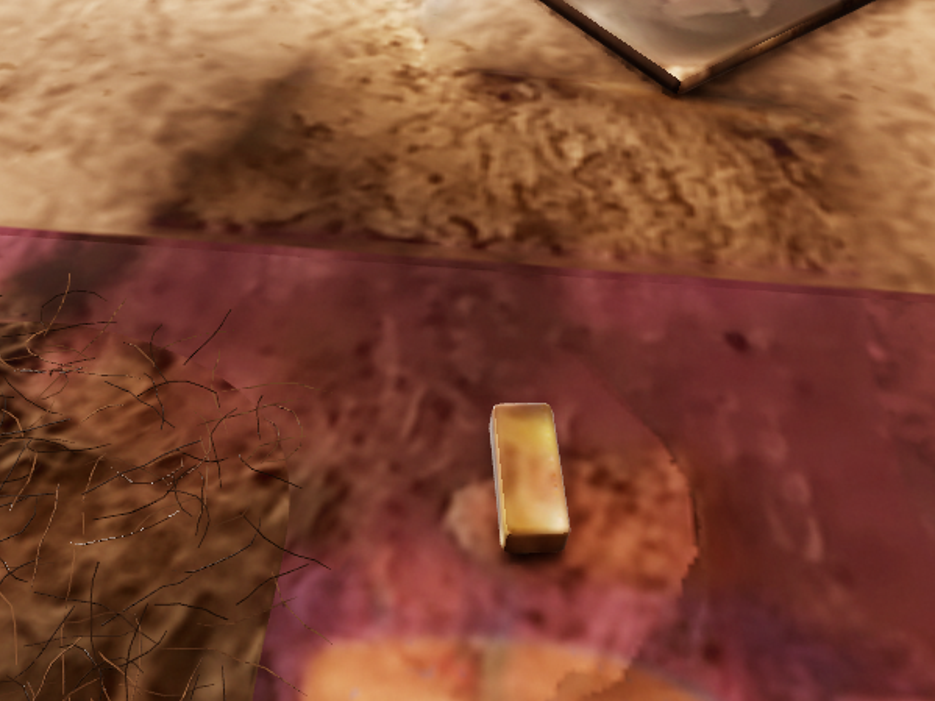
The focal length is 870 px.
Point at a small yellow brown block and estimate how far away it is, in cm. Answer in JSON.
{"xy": [529, 472], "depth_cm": 29.1}
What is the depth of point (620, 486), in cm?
30.5
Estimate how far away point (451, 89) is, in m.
0.435
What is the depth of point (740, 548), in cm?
29.2
